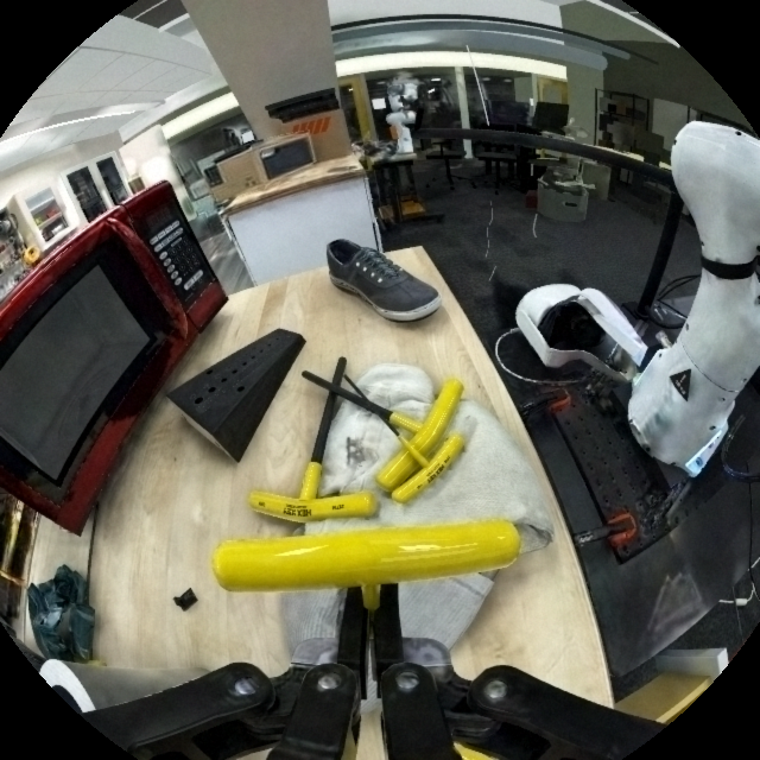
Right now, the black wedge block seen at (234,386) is thirty-two centimetres from the gripper tips.
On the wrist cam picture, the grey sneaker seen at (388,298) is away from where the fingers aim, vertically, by seventeen centimetres up.
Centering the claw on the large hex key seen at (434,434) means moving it five centimetres right and two centimetres up.
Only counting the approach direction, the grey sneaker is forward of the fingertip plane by thirty-four centimetres.
